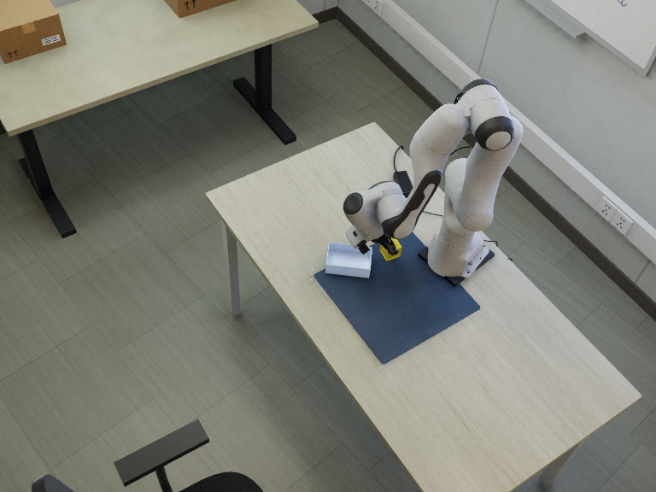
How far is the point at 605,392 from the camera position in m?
2.262

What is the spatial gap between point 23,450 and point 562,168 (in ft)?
8.348

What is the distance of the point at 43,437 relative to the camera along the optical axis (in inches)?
111.64

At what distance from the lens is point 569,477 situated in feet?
9.392

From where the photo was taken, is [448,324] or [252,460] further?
[252,460]

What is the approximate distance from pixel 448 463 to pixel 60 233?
2144 mm

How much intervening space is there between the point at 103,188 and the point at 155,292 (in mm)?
686

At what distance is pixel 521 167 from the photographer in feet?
12.121

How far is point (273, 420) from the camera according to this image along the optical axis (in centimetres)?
293.4

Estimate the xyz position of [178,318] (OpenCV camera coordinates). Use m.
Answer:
(-0.642, 0.309, 3.197)

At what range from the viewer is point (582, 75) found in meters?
3.119

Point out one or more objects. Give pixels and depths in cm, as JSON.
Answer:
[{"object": "white box", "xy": [346, 260], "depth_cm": 250.9}]

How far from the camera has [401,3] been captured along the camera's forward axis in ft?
13.034

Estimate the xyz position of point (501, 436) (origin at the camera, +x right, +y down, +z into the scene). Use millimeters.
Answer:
(502, 551, 2153)

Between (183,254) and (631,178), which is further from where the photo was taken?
(183,254)

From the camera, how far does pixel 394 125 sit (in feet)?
13.209

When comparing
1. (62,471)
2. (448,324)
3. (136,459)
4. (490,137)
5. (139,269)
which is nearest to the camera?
(490,137)

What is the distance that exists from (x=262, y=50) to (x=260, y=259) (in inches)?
60.54
